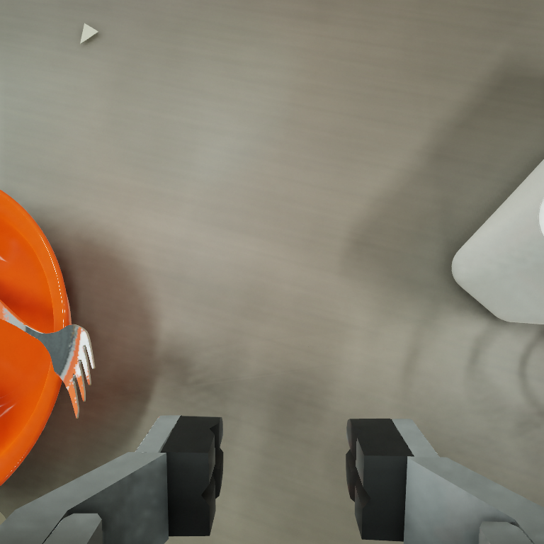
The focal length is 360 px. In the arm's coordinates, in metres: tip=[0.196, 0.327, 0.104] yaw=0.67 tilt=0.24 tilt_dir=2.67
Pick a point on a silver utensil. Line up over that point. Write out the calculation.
Silver utensil: at (66, 358)
Going straight down, the gripper lands at: (301, 369)
Gap right in the picture: about -0.100 m
Gap up in the picture: about 0.012 m
Picture right, in the arm's axes = (cos(yaw), sin(yaw)) = (cos(0.67), sin(0.67)) = (0.784, 0.621)
Picture up, in the arm's axes = (-sin(yaw), cos(yaw)) = (-0.621, 0.784)
Move = gap right * picture right + gap up * picture up = -0.100 * (0.784, 0.621) + 0.012 * (-0.621, 0.784) = (-0.086, -0.053) m
Goal = tip + move = (0.196, 0.327) + (-0.086, -0.053) = (0.110, 0.274) m
Length of the move = sqrt((-0.086)^2 + (-0.053)^2) = 0.101 m
Lined up before the move (within 0.02 m)? 0.101 >= 0.02, so no
